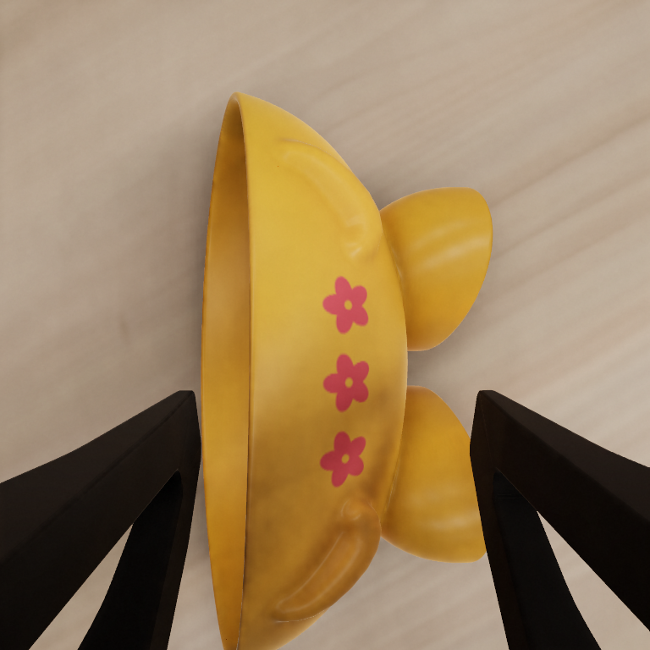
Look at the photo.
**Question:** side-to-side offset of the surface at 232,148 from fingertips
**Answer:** 2.6 centimeters left.

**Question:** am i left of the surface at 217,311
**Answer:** No.

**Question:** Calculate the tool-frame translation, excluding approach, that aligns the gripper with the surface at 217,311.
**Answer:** 3.3 centimeters left, 1.3 centimeters down.

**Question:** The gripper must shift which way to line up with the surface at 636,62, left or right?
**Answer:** Right.

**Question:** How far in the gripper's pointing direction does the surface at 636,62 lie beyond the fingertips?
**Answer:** Approx. 11.1 centimeters.

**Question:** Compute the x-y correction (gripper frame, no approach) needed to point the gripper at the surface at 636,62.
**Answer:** 9.2 centimeters right, 5.0 centimeters up.

